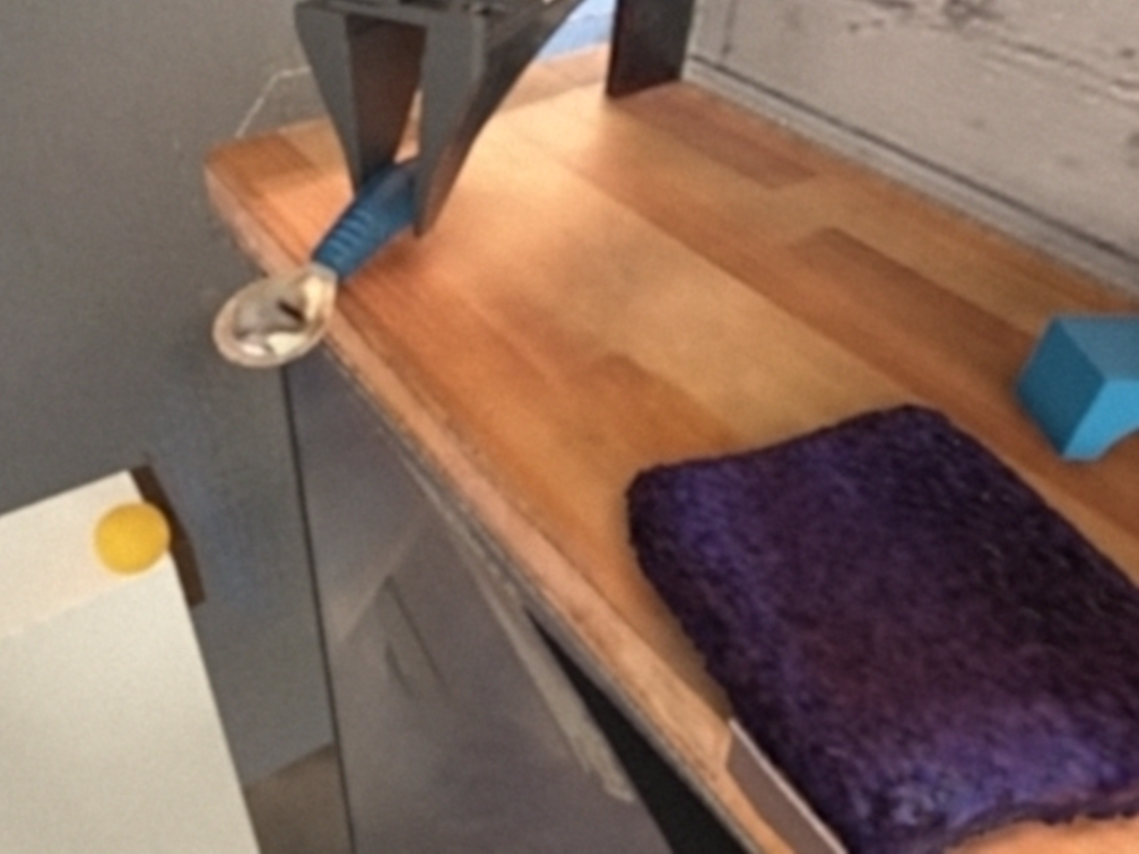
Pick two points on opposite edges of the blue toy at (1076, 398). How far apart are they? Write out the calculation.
Physical size ≈ 4.1 cm
Edge pixels: (1076, 316), (1076, 457)
Size in the image = 457 - 316 = 141 px
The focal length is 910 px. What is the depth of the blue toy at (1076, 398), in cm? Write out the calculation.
Distance = focal length × physical size / size in the image = 910 × 4.1 / 141 = 26.5 cm
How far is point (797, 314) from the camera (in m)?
0.321
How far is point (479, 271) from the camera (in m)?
0.341
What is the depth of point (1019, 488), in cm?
24.1
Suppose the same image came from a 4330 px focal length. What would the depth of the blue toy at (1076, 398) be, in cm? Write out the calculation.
Distance = focal length × physical size / size in the image = 4330 × 4.1 / 141 = 125.9 cm
